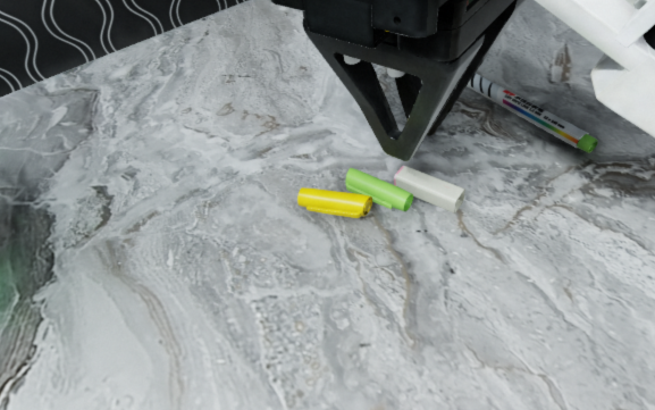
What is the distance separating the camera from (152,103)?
1.178ft

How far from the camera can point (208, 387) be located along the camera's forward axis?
0.643 feet

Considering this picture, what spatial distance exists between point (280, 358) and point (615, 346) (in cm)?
14.3

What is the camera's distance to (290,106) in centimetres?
33.0

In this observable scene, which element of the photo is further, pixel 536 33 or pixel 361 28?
pixel 536 33

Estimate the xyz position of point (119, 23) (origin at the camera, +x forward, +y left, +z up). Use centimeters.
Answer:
(48.1, 23.2, 20.2)

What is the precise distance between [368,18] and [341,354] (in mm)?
140

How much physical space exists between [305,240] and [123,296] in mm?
104

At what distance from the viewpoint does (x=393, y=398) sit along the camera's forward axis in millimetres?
183

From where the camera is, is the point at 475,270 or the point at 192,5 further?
the point at 192,5

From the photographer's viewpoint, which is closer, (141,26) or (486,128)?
(486,128)

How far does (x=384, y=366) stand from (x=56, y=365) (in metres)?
0.161

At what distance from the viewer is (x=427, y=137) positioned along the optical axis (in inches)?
11.27

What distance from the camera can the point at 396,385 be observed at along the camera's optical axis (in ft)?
0.612

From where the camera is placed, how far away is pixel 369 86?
0.652ft

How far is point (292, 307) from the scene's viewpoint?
0.217 m

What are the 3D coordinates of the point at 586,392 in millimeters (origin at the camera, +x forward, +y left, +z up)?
(176, -102, -74)
